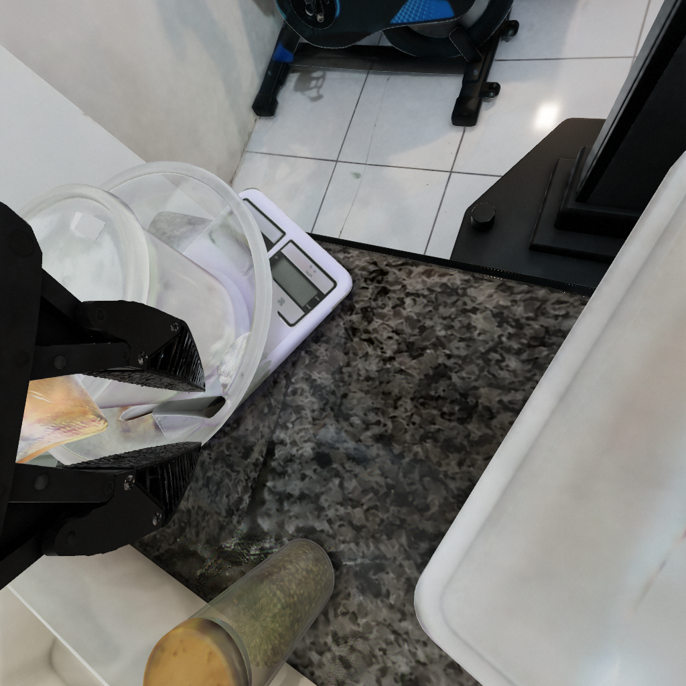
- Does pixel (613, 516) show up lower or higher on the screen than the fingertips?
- lower
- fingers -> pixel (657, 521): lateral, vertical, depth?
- 24.1 centimeters to the right / 5.2 centimeters down / 1.0 centimeters forward
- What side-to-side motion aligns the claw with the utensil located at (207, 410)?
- 0.2 centimeters to the right
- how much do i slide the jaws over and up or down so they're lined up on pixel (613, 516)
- 22.3 centimeters to the right / 5.1 centimeters down
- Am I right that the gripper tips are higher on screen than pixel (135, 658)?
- yes
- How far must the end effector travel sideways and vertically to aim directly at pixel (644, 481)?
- 23.8 centimeters to the right / 3.3 centimeters down
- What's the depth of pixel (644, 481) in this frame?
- 18.2 centimeters
